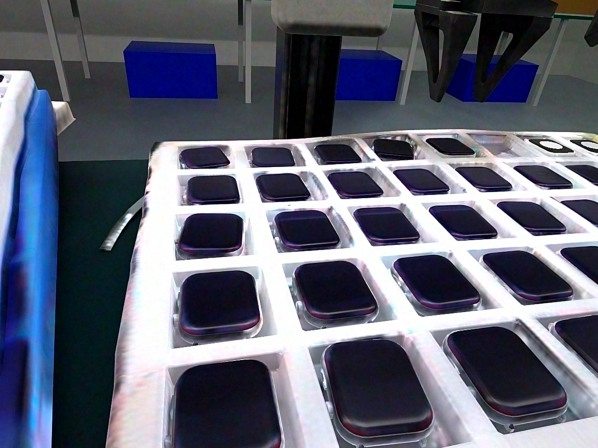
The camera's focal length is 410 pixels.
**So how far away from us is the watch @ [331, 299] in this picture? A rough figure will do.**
Maybe 20 centimeters.

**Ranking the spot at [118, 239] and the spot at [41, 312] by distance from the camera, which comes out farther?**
The more distant is the spot at [118, 239].

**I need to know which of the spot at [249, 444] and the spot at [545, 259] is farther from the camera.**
My answer is the spot at [545, 259].

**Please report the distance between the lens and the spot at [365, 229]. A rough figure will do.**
I'd say 26 centimeters.

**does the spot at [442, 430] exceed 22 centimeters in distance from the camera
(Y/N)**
N

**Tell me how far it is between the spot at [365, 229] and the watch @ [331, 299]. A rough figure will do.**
Close to 7 centimeters.

